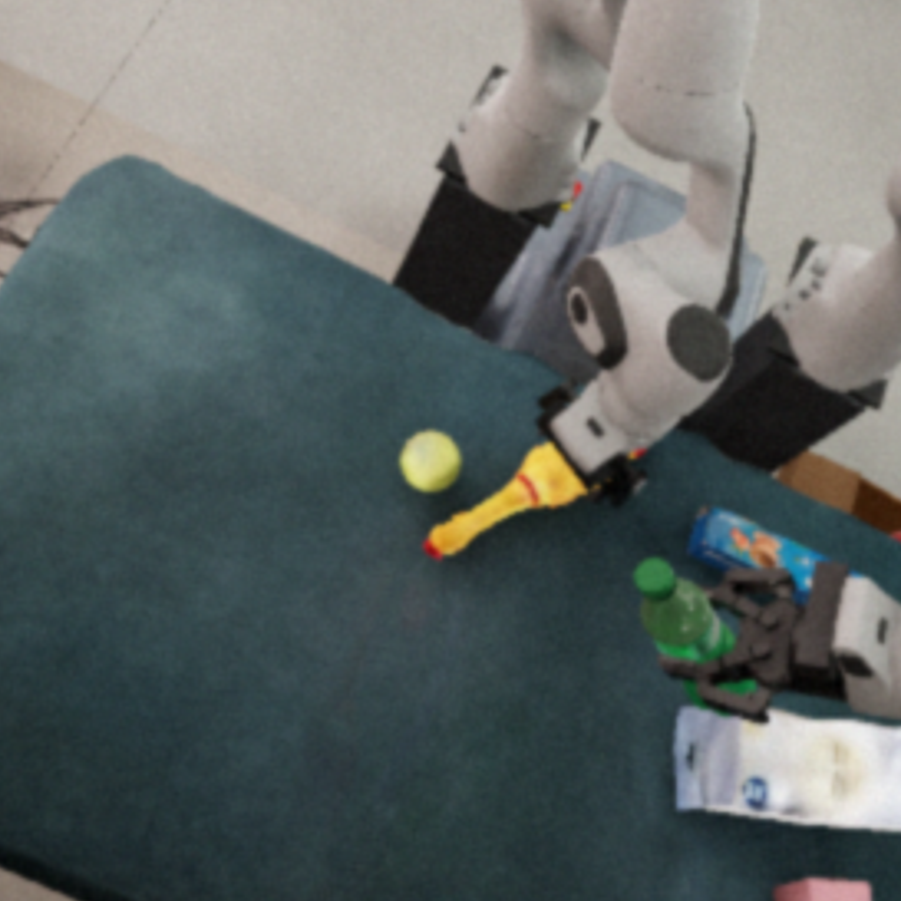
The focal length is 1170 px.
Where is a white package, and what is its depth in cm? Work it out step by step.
Location: (787, 750)
Edge pixels: (789, 821), (802, 716)
Span in pixels = √((802 − 789)² + (821 − 716)²) = 106 px
Physical span ≈ 10.3 cm
Depth = focal length × physical span / span in pixels = 1170 × 10.3 / 106 = 113.7 cm
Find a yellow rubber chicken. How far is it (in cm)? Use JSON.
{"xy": [559, 480], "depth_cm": 132.2}
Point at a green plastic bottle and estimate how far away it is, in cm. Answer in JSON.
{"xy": [698, 638], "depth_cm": 101.8}
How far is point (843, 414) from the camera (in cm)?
158.0
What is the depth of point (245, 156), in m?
2.337
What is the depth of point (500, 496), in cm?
131.2
